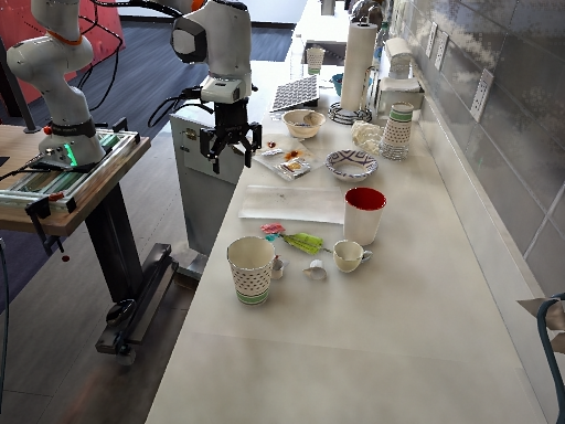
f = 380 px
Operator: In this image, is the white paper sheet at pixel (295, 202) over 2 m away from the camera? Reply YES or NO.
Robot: NO.
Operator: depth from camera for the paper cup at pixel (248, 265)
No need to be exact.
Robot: Approx. 0.7 m.
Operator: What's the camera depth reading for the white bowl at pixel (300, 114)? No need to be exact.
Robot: Approx. 1.4 m.
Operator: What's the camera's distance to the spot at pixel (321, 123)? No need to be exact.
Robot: Approx. 1.3 m.
